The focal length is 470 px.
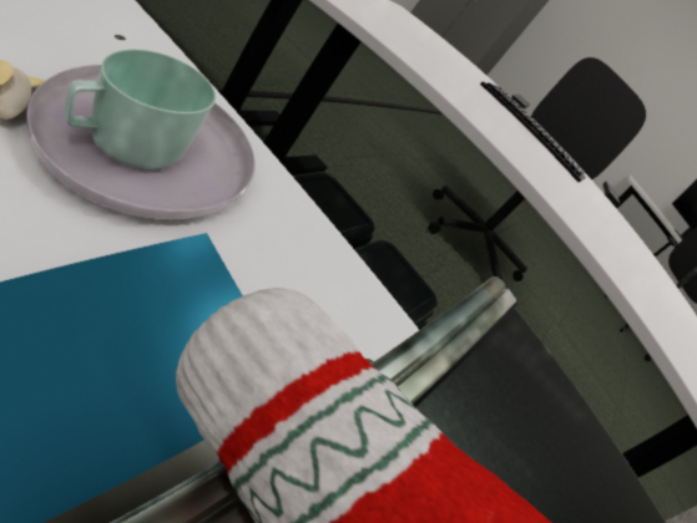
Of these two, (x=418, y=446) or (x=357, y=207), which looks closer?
(x=418, y=446)

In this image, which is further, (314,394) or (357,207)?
(357,207)

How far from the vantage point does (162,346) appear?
0.274 m

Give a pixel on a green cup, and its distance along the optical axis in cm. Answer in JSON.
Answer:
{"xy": [147, 127], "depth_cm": 39.5}

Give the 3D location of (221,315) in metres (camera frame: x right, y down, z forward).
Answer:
(-0.024, 0.010, 0.085)

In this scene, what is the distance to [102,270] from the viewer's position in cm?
27.4

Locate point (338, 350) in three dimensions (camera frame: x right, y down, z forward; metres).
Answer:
(-0.002, 0.016, 0.085)

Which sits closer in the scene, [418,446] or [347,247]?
[418,446]

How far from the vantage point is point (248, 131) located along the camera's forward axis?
617 millimetres

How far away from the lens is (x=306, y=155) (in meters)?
1.917

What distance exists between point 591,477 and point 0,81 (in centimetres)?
53.9

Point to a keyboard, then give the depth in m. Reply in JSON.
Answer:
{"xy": [554, 151], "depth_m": 1.077}

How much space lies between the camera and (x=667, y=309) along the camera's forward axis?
857 mm

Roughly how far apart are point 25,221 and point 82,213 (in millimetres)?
55

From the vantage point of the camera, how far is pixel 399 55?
795 millimetres

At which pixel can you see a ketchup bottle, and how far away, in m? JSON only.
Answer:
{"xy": [370, 516], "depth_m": 0.063}

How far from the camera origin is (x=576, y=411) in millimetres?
206

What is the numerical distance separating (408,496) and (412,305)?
130.3 centimetres

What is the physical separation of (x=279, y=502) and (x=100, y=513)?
0.192 m

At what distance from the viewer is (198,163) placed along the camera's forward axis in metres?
0.500
